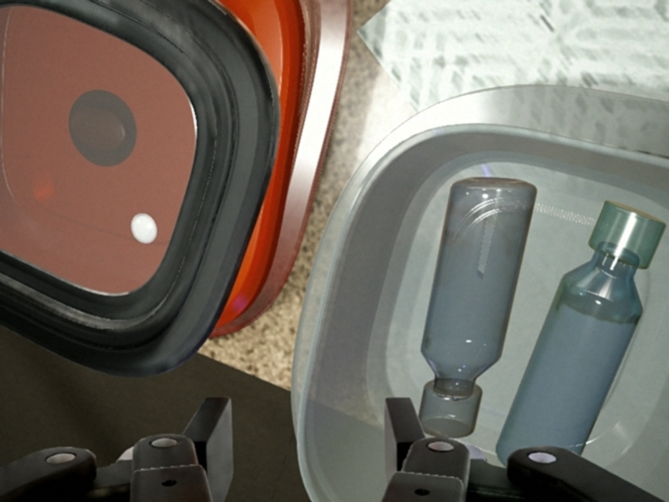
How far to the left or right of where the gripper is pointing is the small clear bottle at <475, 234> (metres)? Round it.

I need to move sideways to line up with the small clear bottle at <475, 234>, and the move is 0.06 m right.

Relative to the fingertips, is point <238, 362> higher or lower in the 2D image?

Point <238, 362> is higher in the 2D image.

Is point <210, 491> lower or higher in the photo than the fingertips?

In the photo, point <210, 491> appears lower than the fingertips.

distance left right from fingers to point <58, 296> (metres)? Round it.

To be in line with point <58, 296>, the fingertips should slide 0.11 m left.

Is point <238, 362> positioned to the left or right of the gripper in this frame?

Relative to my fingers, point <238, 362> is on my left.

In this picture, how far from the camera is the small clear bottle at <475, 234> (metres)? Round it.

The distance between the lens and the small clear bottle at <475, 234> is 0.27 m.

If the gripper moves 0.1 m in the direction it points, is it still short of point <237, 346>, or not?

Yes

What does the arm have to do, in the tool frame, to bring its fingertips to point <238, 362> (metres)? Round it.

Using the gripper's own axes, the move from the fingertips to point <238, 362> is 0.04 m left, 0.02 m down and 0.16 m forward.

